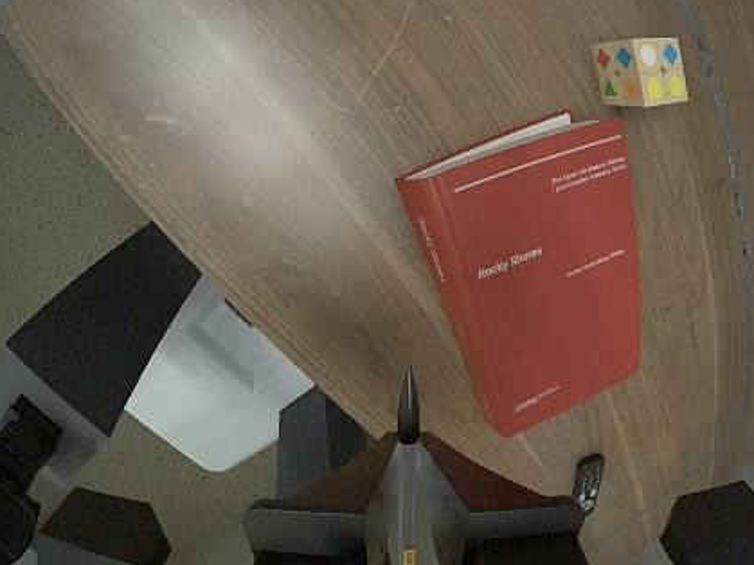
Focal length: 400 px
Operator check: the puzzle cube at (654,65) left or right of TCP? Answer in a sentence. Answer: The lateral correction needed for the puzzle cube at (654,65) is to the right.
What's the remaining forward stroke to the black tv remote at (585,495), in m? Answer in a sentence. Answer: Measured along the approach axis, the fingertips are short of the black tv remote at (585,495) by 0.236 m.
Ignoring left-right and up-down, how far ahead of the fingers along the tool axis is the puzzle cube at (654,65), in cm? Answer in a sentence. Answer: Depth-wise, along the approach, the puzzle cube at (654,65) lies in front of the fingers by 11.4 cm.
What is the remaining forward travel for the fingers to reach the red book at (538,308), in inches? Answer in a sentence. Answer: For the fingertips to be even with the red book at (538,308), the arm must advance 5.6 in.
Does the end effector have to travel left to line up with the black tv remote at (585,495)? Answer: no
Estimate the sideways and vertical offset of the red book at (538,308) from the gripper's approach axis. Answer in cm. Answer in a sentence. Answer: In the end effector's frame, pointing the fingers straight at the red book at (538,308) calls for a shift of 9.8 cm right and 1.1 cm up.
